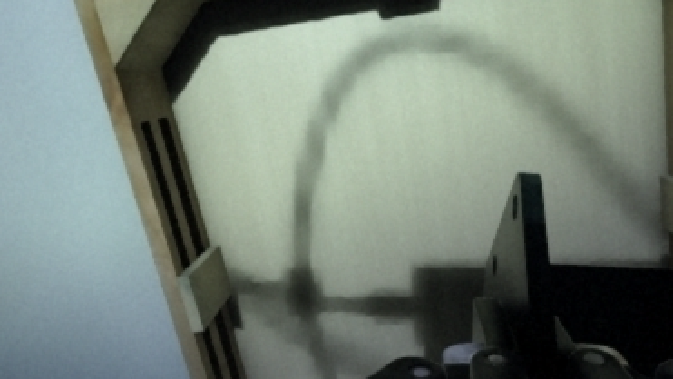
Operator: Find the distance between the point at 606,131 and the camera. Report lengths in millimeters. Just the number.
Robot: 285
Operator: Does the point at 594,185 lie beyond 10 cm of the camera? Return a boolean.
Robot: True
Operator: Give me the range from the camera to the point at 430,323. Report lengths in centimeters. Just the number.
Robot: 31.9
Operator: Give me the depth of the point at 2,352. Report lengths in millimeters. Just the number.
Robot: 354
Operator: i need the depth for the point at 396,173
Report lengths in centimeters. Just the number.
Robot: 30.2
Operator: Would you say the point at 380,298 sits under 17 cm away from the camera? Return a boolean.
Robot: False
